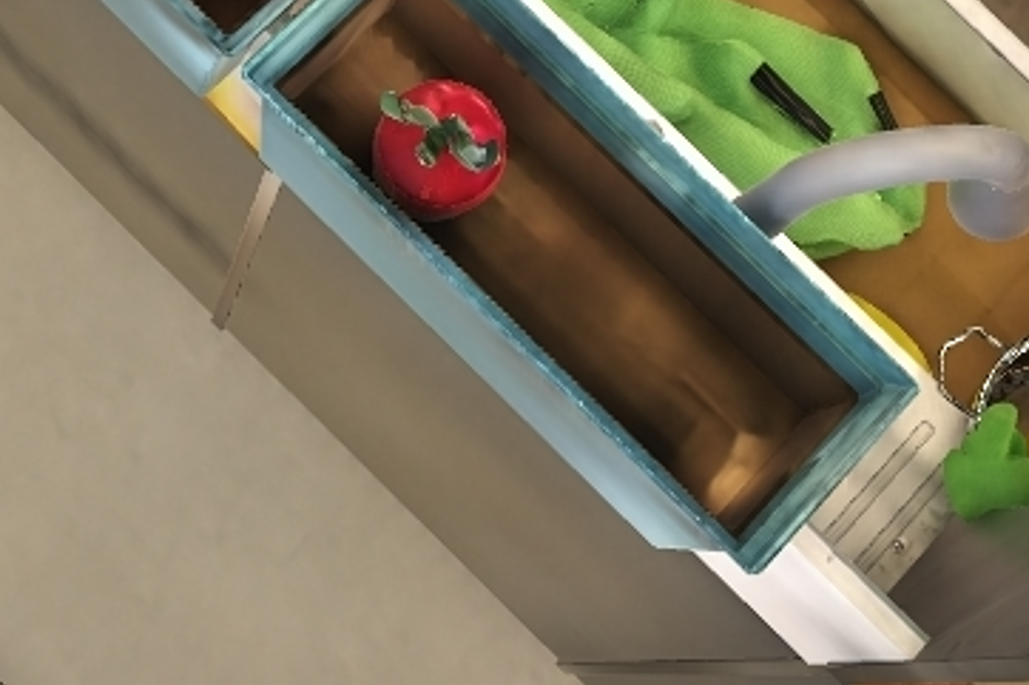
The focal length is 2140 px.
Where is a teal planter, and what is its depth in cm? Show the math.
Location: (598, 251)
Endpoints: (308, 3), (823, 500)
Size in pixels = sqrt((823 - 308)^2 + (500 - 3)^2) = 716 px
Actual size: about 26.5 cm
Depth = focal length * actual size / size in pixels = 2140 * 26.5 / 716 = 79.2 cm
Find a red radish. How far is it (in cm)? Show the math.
Location: (416, 140)
Endpoints: (439, 80), (439, 216)
Size in pixels = 216 - 80 = 136 px
Actual size: about 5.1 cm
Depth = focal length * actual size / size in pixels = 2140 * 5.1 / 136 = 80.2 cm
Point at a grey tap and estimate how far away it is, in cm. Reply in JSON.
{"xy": [984, 194], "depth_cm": 81.2}
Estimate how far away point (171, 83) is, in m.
1.072
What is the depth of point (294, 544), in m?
1.479
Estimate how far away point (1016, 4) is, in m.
1.639
